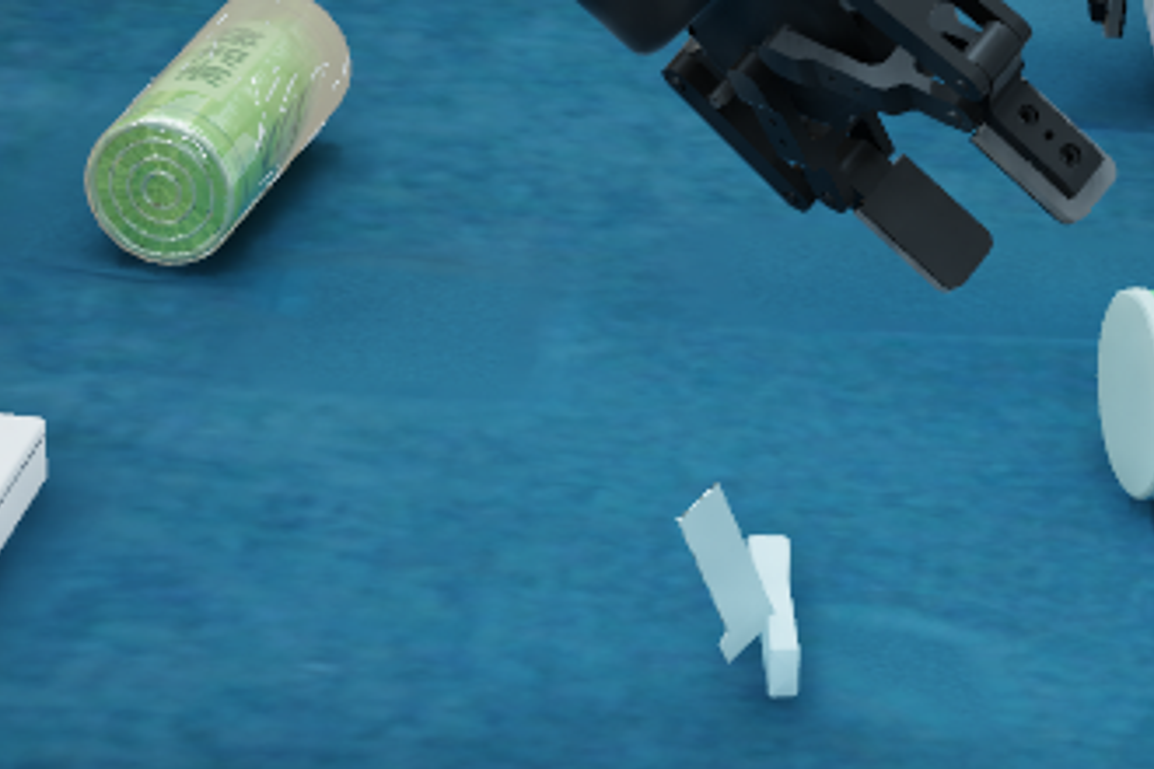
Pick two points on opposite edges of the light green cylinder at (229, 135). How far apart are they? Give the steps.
True span: about 5.5 cm
Endpoints: (161, 72), (275, 178)
Span in pixels = sqrt((275 - 161)^2 + (178 - 72)^2) = 156 px
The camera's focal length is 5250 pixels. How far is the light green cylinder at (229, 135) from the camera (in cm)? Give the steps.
Distance from the camera = focal length * true span / span in pixels = 5250 * 5.5 / 156 = 185.1 cm
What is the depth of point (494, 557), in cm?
165.4
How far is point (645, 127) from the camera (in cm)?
197.9
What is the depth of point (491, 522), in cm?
167.6
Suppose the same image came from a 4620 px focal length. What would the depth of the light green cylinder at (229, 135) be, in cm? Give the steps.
Distance from the camera = focal length * true span / span in pixels = 4620 * 5.5 / 156 = 162.9 cm
